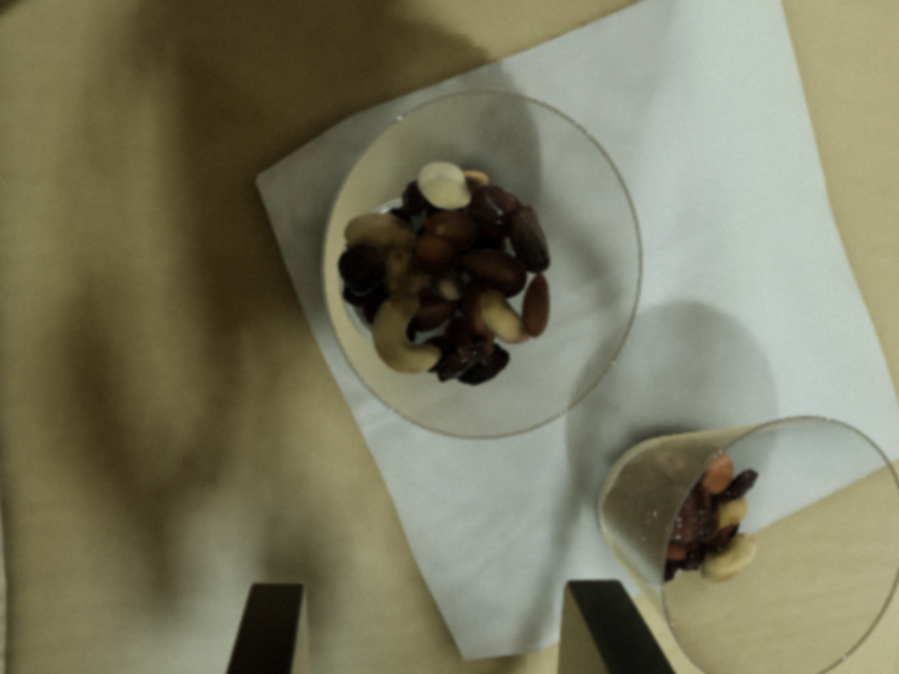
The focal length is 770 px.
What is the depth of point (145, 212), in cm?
24.4
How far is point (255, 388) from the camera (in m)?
0.261
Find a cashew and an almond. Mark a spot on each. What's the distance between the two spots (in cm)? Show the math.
Cashew: pixel (384, 341), depth: about 23.0 cm
Almond: pixel (535, 311), depth: about 23.0 cm
Gap in the image plane: about 4.6 cm
Depth gap = 23.0 - 23.0 = 0.0 cm
Straight-line distance = sqrt(gap in the image plane^2 + depth gap^2) = sqrt(4.6^2 + 0.0^2) = 4.6 cm
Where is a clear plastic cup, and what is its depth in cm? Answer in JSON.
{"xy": [800, 517], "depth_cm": 27.9}
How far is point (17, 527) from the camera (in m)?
0.251
